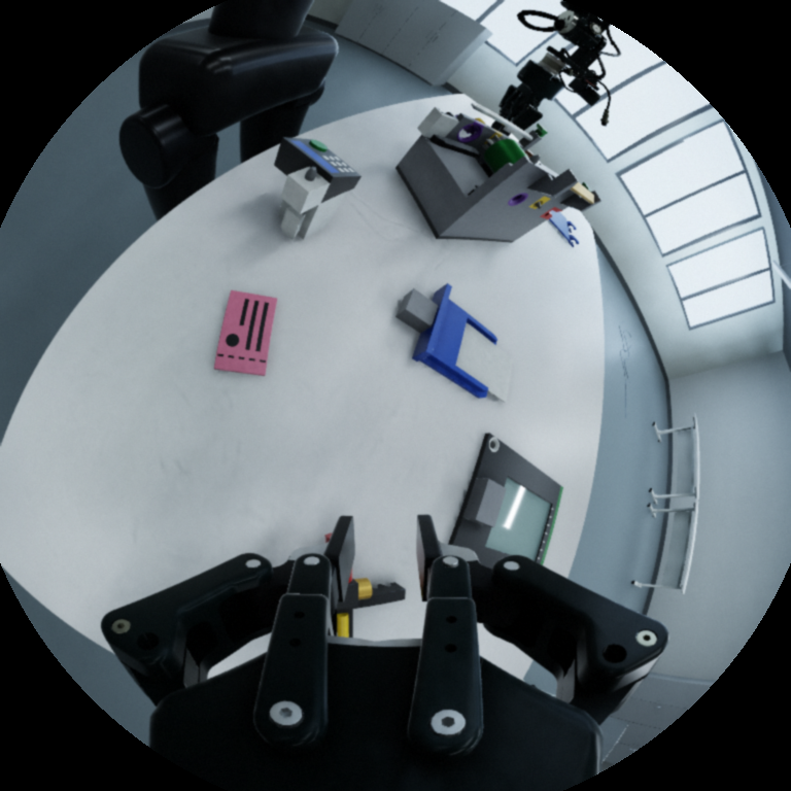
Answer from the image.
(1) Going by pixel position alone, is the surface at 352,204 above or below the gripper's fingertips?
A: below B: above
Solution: B
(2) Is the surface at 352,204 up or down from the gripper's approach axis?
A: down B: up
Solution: B
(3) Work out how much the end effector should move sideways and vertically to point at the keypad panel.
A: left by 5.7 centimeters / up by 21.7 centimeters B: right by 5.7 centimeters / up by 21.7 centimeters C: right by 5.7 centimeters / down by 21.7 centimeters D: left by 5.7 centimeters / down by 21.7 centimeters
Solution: A
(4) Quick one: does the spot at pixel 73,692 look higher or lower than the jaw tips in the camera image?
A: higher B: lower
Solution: B
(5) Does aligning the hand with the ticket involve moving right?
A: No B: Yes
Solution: A
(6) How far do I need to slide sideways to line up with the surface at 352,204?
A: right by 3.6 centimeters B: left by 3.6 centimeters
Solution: B
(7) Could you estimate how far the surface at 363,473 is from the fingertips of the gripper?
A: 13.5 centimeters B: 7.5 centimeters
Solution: B
